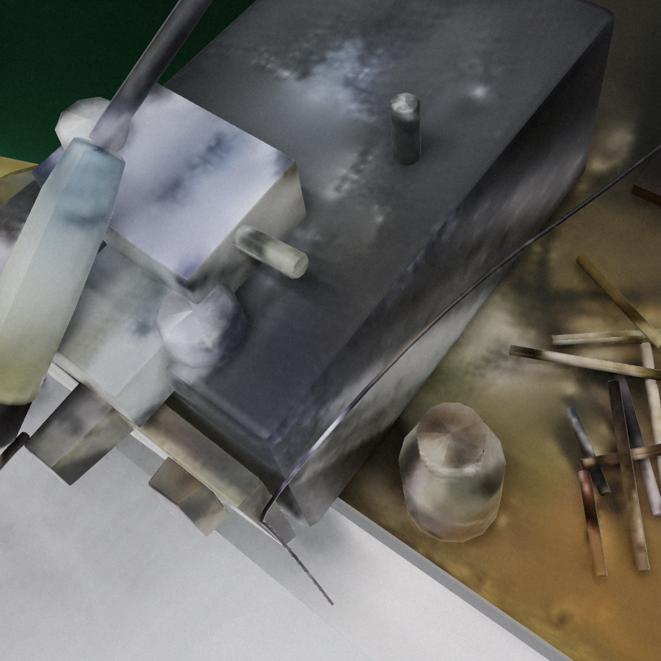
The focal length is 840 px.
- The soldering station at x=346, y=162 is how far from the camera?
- 0.227 metres
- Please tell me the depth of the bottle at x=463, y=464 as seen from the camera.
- 0.206 metres
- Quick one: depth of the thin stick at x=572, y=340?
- 0.265 metres
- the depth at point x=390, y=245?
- 0.211 metres
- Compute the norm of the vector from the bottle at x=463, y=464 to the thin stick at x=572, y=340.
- 0.079 metres
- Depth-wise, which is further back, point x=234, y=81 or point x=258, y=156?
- point x=234, y=81
